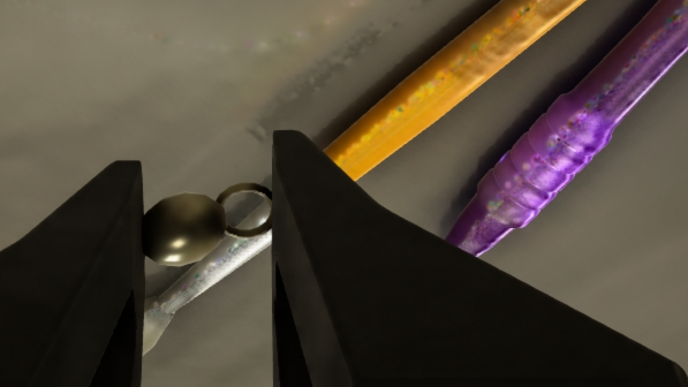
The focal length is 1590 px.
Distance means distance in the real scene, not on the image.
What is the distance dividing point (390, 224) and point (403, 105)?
130 millimetres

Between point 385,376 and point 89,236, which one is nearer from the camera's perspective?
point 385,376

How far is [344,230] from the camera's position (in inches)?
4.70

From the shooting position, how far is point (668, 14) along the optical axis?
242 millimetres

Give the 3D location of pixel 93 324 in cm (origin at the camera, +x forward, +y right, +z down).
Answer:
(12.3, -1.9, 1.0)

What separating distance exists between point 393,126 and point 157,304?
0.056 m

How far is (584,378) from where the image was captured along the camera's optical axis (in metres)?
0.089

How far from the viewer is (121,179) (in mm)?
150

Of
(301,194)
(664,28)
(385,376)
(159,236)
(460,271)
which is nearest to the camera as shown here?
(385,376)

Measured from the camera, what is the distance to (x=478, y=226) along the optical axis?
0.871 feet

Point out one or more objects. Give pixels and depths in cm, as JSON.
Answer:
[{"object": "small oval charm", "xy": [179, 234], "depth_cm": 15.9}, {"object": "yellow paintbrush", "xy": [349, 150], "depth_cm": 25.6}]

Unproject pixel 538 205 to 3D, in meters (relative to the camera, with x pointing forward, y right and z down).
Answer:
(0.261, 0.032, 0.002)

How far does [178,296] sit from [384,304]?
0.177 m

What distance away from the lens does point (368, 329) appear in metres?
0.096

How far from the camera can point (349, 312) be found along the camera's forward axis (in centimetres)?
10.0

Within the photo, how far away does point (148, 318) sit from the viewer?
27.7 centimetres

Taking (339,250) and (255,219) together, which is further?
(255,219)

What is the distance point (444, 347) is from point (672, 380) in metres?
0.013
